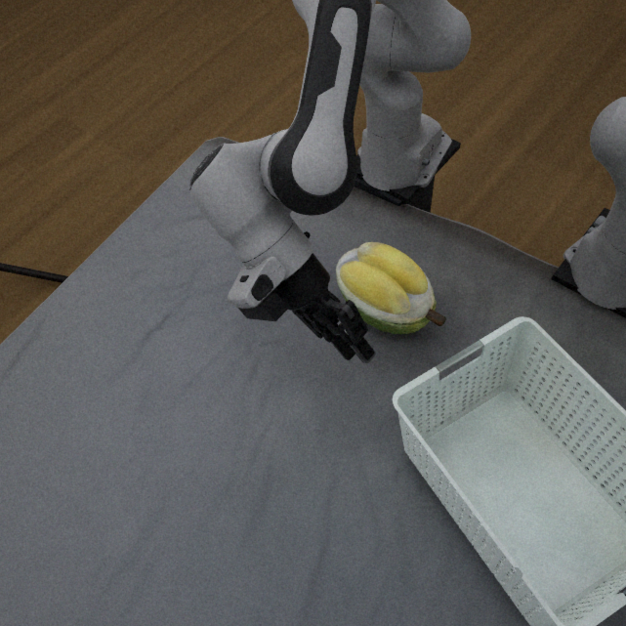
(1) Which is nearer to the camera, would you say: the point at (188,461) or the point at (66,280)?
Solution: the point at (188,461)
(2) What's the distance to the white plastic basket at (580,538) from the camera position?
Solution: 958mm
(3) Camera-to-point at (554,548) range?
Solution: 955mm
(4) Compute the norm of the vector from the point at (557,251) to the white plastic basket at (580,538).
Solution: 1115mm
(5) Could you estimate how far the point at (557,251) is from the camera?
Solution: 1882mm
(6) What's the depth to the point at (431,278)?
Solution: 1222mm
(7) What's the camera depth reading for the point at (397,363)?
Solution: 1136mm
